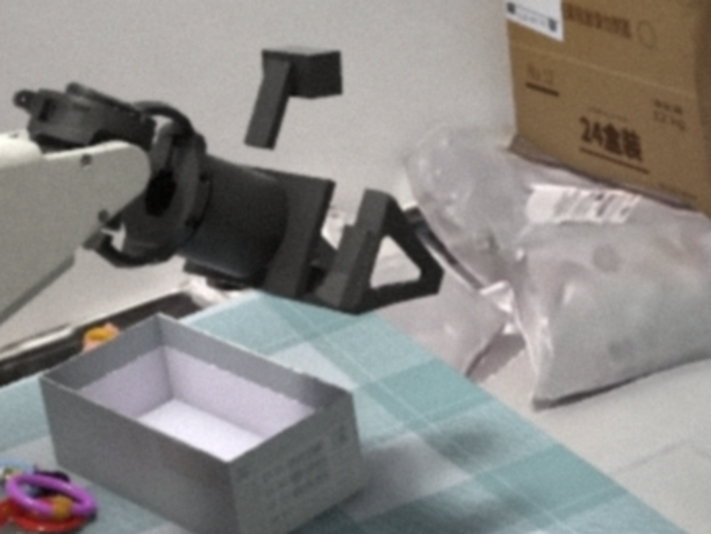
Tell me the distance between the camera and the grey open box at [139, 438]. Measure in feet. No need to be exact. Number only.
5
Is it the case that the purple bangle at [48, 485] lies farther from the camera than the grey plastic bag at [679, 291]? Yes or no?
No
What's the distance to the spot at pixel [91, 104] from the camera position, in feet? No need to be exact. Number only.
4
Please tell me the depth of the spot at pixel [584, 54] as seen from the camera. Measure in feet. No need to be exact. Number only.
8
what is distance of the spot at pixel [545, 153] to the camera
Measure in feet. No need to be exact. Number only.
9
What distance separates the spot at pixel [132, 388] from the camera, in feet? No need to be exact. Number only.
5
